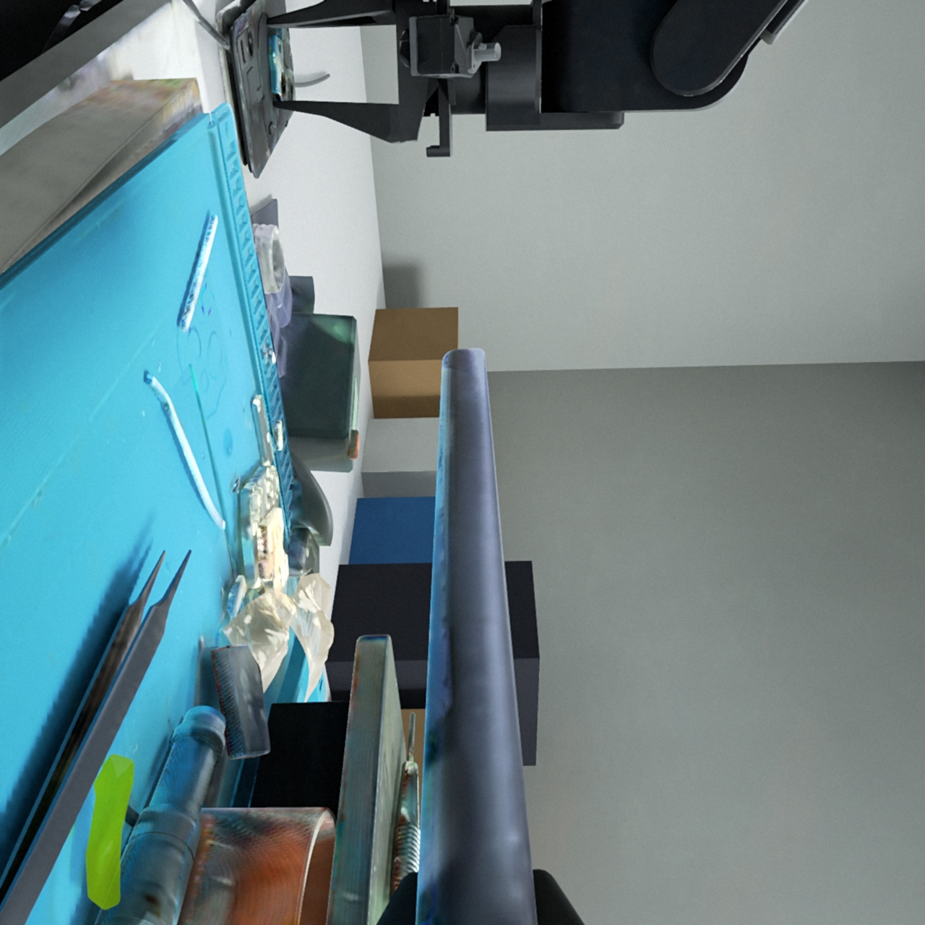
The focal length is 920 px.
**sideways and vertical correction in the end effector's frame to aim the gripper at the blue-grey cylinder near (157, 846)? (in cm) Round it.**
The sideways and vertical offset from the gripper's axis to the blue-grey cylinder near (157, 846) is 8 cm to the left and 8 cm down.

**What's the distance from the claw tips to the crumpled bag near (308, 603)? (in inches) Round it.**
About 11 in.

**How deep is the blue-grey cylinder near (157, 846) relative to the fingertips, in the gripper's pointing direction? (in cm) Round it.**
Approximately 10 cm.

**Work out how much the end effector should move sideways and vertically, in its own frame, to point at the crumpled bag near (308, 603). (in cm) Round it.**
To line the gripper up with the crumpled bag near (308, 603) in its own frame, it should move 6 cm to the left and 9 cm down.

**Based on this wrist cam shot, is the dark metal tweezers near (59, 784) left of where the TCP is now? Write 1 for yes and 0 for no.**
1

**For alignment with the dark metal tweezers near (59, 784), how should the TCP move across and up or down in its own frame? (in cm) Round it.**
Go 8 cm to the left and 4 cm down.

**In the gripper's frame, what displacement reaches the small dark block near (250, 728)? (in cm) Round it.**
The TCP reaches the small dark block near (250, 728) after a tool-frame translation of 7 cm to the left, 9 cm down and 17 cm forward.

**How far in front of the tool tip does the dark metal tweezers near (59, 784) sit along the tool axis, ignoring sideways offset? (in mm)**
Approx. 78 mm.

